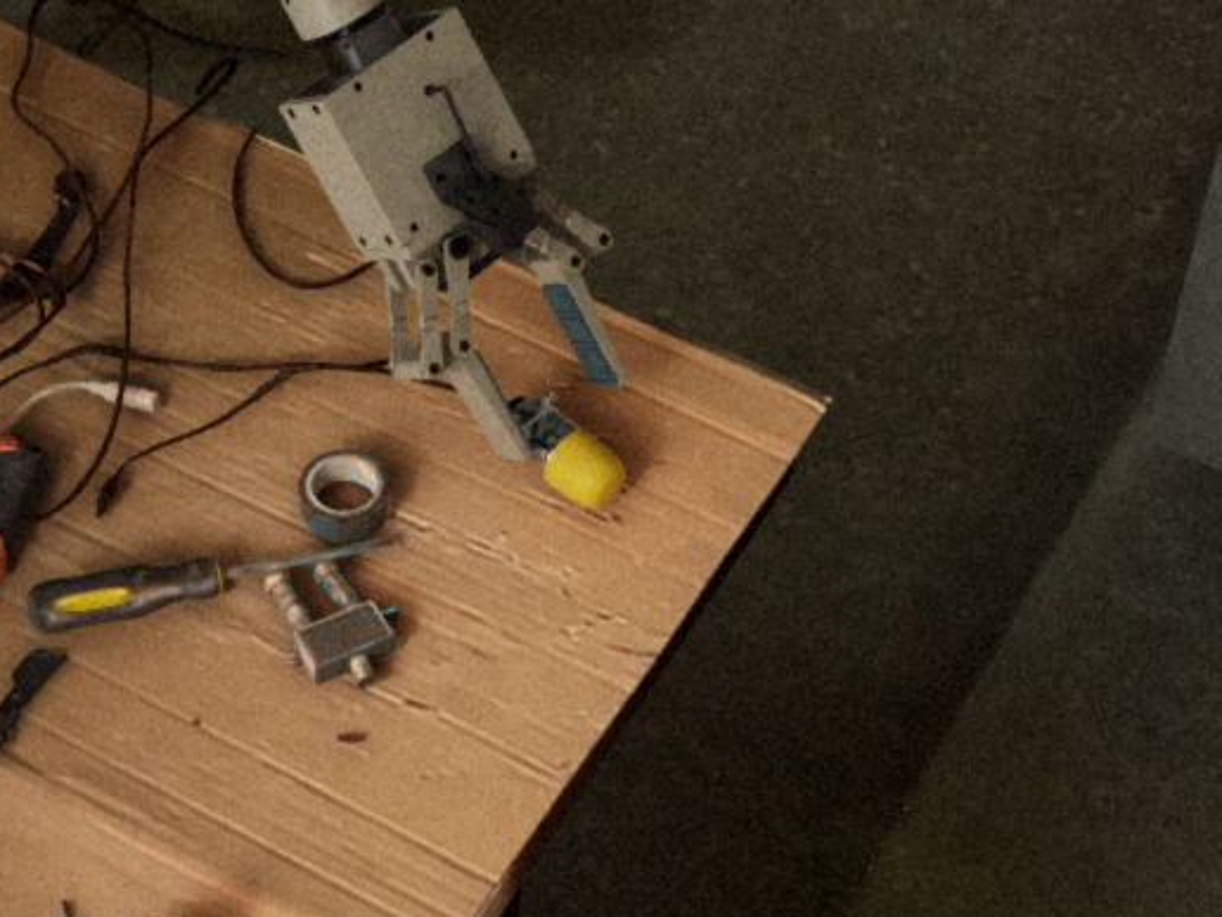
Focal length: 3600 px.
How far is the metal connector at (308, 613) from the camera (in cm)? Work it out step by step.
Actual span: about 6.3 cm
Edges: (265, 583), (377, 660)
Span in the image = sqrt((377 - 265)^2 + (660 - 583)^2) = 136 px
Distance from the camera = focal length * actual span / span in the image = 3600 * 6.3 / 136 = 166.8 cm
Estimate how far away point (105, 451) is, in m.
1.662
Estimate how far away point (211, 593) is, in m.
1.619
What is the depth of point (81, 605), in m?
1.600
